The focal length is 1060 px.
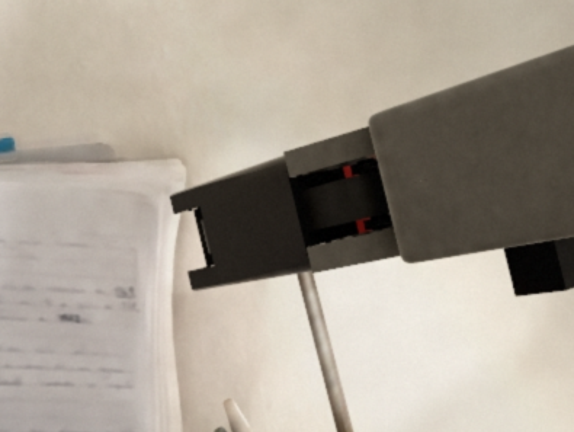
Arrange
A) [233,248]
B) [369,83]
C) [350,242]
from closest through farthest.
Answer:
[350,242] < [233,248] < [369,83]

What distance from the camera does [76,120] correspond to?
0.569 m

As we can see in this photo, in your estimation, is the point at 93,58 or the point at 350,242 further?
the point at 93,58

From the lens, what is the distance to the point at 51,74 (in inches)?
22.07

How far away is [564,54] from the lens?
25.2 centimetres

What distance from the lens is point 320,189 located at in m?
0.349

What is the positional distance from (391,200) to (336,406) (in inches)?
8.04

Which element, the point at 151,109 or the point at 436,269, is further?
the point at 436,269

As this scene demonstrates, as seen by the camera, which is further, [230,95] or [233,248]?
[230,95]

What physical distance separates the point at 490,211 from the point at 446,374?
0.394m

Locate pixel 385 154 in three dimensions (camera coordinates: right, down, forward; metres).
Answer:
(0.028, -0.018, 0.306)

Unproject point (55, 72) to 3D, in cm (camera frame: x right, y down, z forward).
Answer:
(-12.2, -7.6, 56.1)

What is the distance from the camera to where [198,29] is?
572mm

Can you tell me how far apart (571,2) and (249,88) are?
7.75 inches

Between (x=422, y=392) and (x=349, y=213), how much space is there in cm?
34.1

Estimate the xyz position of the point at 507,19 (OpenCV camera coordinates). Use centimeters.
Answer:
(12.7, -11.3, 61.1)

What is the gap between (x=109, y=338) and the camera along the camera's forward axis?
55.0 cm

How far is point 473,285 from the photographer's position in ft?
2.125

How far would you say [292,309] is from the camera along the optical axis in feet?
2.049

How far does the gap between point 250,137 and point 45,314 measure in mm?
148

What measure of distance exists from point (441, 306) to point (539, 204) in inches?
15.16

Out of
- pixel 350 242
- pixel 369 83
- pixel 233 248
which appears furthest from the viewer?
pixel 369 83

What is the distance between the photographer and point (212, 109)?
1.918 feet
